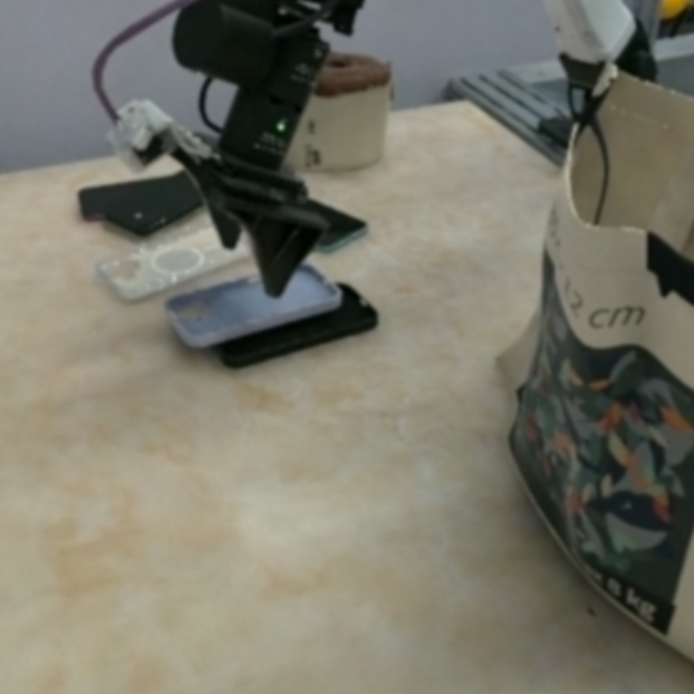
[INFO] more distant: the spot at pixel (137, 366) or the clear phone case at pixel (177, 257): the clear phone case at pixel (177, 257)
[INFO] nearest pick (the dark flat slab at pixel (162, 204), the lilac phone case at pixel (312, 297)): the lilac phone case
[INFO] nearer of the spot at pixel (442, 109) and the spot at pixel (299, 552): the spot at pixel (299, 552)
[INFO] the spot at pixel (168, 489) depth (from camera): 0.671 metres
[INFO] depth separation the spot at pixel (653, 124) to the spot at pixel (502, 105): 0.636 metres
